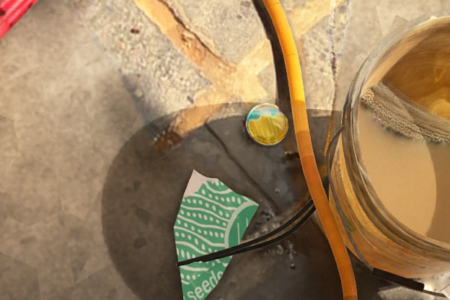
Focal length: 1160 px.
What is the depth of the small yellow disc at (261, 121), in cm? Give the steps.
True size ≈ 5.2 cm
Edge pixels: (248, 115), (286, 134)
Size in pixels = √((286 - 248)² + (134 - 115)²) = 42 px
Depth = focal length · true size / size in pixels = 1160 · 5.2 / 42 = 143.6 cm
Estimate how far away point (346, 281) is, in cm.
133.3
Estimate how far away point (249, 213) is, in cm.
138.5
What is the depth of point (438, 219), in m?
1.286
